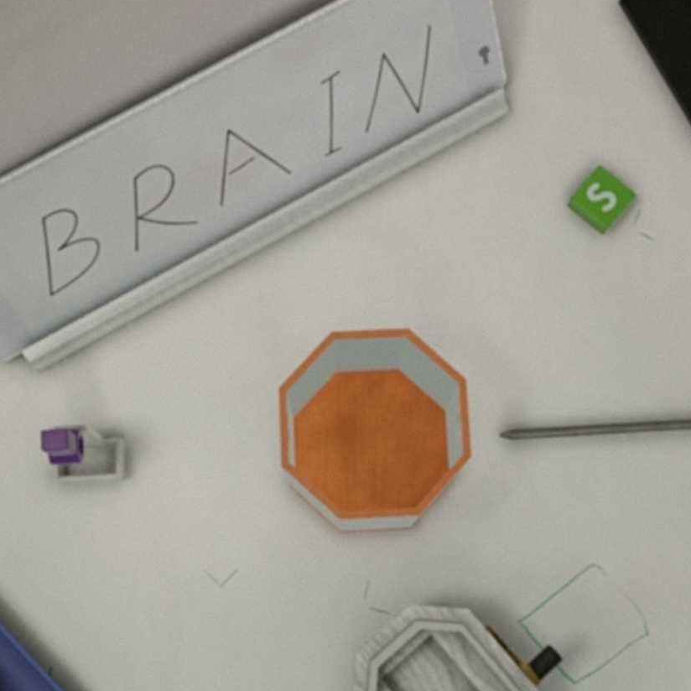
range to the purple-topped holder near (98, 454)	79.9 cm
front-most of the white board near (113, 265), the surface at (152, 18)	The surface at (152, 18)
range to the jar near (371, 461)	79.6 cm
